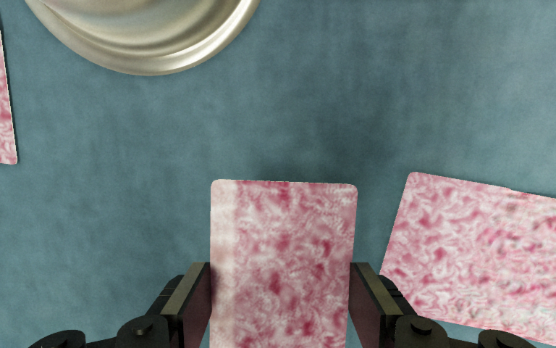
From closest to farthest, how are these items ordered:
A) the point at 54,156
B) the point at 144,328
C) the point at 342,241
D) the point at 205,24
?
the point at 144,328 < the point at 342,241 < the point at 205,24 < the point at 54,156

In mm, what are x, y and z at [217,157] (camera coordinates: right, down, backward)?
(-34, -9, -169)

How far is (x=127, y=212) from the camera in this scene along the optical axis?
181 millimetres

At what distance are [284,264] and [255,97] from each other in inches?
3.47

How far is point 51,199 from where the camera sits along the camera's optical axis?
18.2 centimetres

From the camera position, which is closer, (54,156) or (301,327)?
(301,327)

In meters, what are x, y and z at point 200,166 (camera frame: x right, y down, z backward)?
(-0.045, -0.004, -0.171)

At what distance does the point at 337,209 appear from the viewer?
0.379 ft

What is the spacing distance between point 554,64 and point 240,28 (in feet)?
0.514

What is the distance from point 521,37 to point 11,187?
0.961 feet

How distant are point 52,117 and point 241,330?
0.509ft

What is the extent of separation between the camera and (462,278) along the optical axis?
0.178 meters

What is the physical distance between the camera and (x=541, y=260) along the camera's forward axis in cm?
17.1

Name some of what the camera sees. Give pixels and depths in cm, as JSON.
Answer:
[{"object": "pink playing card", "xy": [305, 272], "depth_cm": 11.9}]

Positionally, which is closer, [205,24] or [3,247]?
[205,24]

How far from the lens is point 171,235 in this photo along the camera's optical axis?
0.184m

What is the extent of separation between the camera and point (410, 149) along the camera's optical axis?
162mm

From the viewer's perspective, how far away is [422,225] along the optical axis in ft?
0.561
